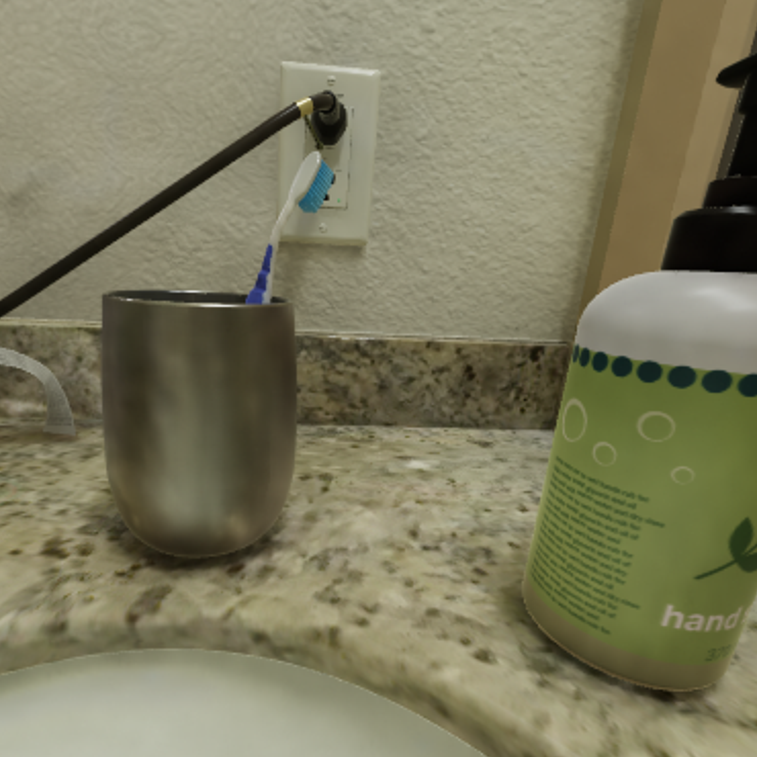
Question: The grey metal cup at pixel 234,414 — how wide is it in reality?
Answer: 8.0 centimetres

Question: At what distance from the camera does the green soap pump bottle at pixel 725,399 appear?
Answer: 12.1 centimetres

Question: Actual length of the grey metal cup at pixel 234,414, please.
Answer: 12.9 centimetres

